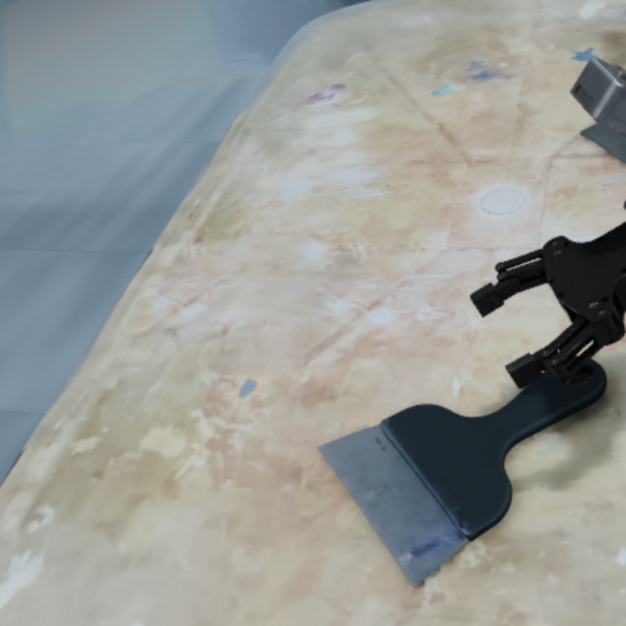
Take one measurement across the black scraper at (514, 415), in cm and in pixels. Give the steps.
Real span ≈ 23.3 cm
Edge pixels: (366, 517), (595, 360)
Apparent span = √((595 − 366)² + (517 − 360)²) = 278 px
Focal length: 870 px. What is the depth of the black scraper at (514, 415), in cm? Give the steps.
Distance from the camera = focal length × real span / apparent span = 870 × 23.3 / 278 = 72.9 cm
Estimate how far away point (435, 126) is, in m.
1.13
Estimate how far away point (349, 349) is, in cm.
82.5
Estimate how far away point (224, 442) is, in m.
0.76
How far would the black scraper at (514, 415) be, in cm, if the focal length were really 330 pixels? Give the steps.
Distance from the camera = focal length × real span / apparent span = 330 × 23.3 / 278 = 27.7 cm
